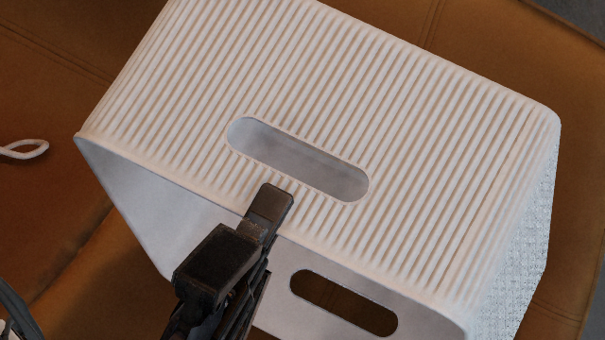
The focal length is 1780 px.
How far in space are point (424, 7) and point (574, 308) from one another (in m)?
0.289

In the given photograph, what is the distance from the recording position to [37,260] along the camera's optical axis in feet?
4.975

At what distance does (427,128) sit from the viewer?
1.131m

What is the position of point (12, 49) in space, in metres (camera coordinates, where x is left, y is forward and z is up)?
(0.269, 1.655, 0.112)

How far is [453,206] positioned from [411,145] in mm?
48

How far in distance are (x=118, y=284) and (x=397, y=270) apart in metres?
0.472

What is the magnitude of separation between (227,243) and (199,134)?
97mm

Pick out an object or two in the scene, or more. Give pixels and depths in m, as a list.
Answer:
- long white cord (35,153): 1.597 m

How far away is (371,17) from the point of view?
144.2 centimetres

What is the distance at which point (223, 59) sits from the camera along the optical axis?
45.67 inches

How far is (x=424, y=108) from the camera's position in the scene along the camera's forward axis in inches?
44.72

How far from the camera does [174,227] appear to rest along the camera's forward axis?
56.78 inches

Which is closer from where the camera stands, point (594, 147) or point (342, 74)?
point (342, 74)

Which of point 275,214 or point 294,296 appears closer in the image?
point 275,214

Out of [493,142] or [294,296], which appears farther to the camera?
[294,296]

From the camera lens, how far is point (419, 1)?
55.89 inches

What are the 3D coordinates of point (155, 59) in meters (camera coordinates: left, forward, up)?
(0.096, 1.162, 0.072)

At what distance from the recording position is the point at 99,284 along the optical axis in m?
1.510
